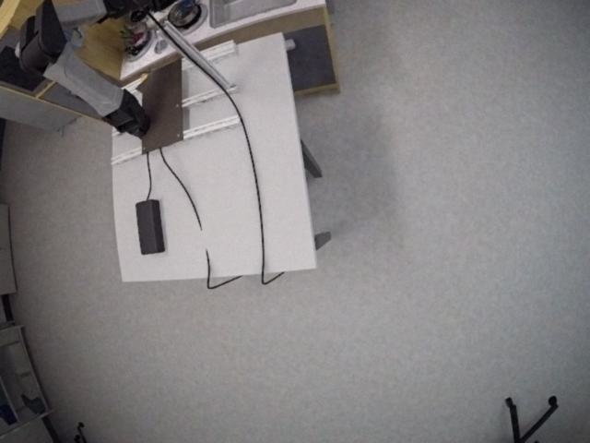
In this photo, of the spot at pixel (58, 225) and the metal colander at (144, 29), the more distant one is the spot at pixel (58, 225).
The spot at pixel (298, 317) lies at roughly 122 centimetres from the camera.
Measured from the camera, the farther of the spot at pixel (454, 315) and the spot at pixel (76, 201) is the spot at pixel (76, 201).
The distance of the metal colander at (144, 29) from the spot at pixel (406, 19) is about 121 centimetres.
